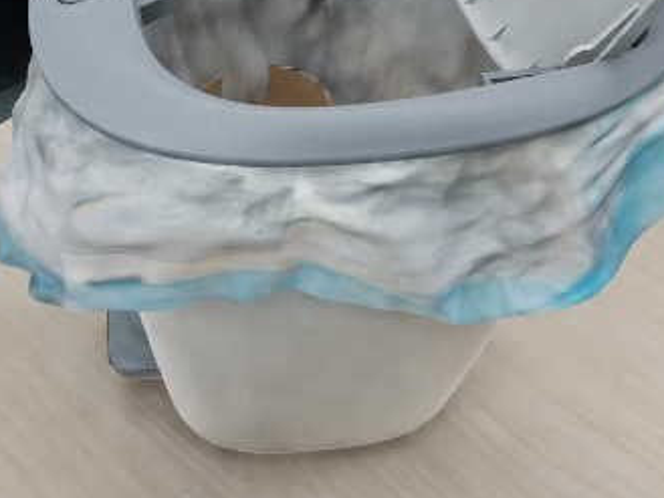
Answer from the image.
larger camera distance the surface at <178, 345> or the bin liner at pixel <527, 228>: the surface at <178, 345>
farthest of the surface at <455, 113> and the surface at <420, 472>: the surface at <420, 472>
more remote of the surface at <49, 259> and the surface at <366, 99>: the surface at <366, 99>
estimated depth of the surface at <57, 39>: 209 mm
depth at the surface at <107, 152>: 195 mm
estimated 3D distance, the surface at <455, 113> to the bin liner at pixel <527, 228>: 52 mm
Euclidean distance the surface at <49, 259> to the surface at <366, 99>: 238 mm
